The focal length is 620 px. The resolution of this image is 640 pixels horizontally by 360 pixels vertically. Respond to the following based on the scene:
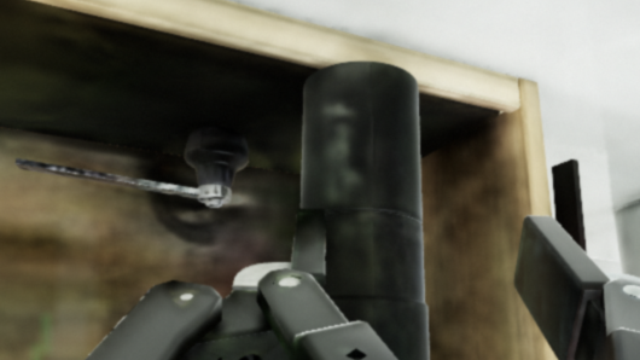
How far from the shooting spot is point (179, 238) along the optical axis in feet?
0.861

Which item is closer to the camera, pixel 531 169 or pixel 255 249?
pixel 531 169

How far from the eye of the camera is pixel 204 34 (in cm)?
17.2

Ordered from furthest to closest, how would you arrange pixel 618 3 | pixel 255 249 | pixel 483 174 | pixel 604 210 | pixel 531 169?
pixel 604 210
pixel 255 249
pixel 483 174
pixel 531 169
pixel 618 3

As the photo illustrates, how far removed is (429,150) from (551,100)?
0.169 feet

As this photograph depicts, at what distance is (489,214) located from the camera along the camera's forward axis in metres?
0.223

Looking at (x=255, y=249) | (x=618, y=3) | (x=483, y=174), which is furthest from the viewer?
(x=255, y=249)

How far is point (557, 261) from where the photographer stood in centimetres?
13.9

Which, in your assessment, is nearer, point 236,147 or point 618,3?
point 618,3

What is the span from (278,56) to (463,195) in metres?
0.098

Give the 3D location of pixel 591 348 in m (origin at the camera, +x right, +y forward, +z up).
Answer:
(0.055, 0.124, -0.034)

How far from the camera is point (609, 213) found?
15.62 inches

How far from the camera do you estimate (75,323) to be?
237mm

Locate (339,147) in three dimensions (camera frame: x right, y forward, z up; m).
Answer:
(0.006, 0.178, 0.009)

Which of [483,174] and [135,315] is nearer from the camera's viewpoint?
[135,315]

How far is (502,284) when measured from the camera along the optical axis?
21.1 centimetres

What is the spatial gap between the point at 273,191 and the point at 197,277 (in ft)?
0.176

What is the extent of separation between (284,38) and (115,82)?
6.2cm

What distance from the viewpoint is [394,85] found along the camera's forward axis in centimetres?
18.5

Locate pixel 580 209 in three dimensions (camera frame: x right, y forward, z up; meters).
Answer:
(0.098, 0.232, -0.011)

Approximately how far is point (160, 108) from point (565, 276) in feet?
0.490

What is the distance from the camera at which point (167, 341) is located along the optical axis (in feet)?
0.322

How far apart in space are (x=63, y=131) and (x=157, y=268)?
67 mm
